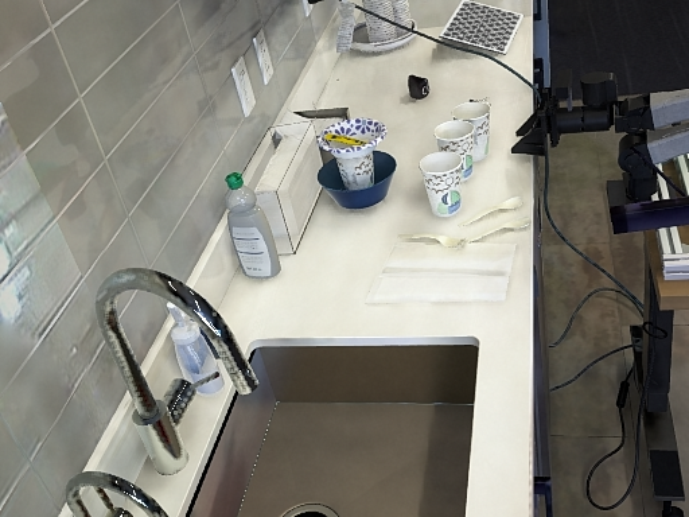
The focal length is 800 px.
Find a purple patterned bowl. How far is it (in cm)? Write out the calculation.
Location: (369, 127)
Endpoints: (317, 138), (383, 138)
Size in the image = 383 - 317 = 66 px
Physical size ~ 14.7 cm
Depth = focal length * physical size / size in the image = 800 * 14.7 / 66 = 178.2 cm
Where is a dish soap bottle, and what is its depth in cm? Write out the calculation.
Location: (253, 263)
Endpoints: (231, 239), (270, 226)
Size in the image = sqrt((270 - 231)**2 + (239 - 226)**2) = 41 px
Physical size ~ 8.3 cm
Depth = focal length * physical size / size in the image = 800 * 8.3 / 41 = 162.0 cm
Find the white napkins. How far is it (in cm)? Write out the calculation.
Location: (456, 267)
Endpoints: (379, 273), (511, 270)
Size in the image = sqrt((511 - 379)**2 + (273 - 270)**2) = 132 px
Physical size ~ 24.8 cm
Depth = focal length * physical size / size in the image = 800 * 24.8 / 132 = 150.3 cm
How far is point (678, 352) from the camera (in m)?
2.39
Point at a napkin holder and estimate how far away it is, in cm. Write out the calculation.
Location: (306, 115)
Endpoints: (296, 113), (349, 113)
Size in the image = 349 - 296 = 53 px
Physical size ~ 13.3 cm
Depth = focal length * physical size / size in the image = 800 * 13.3 / 53 = 200.8 cm
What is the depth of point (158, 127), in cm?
136.4
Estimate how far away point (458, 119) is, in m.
1.75
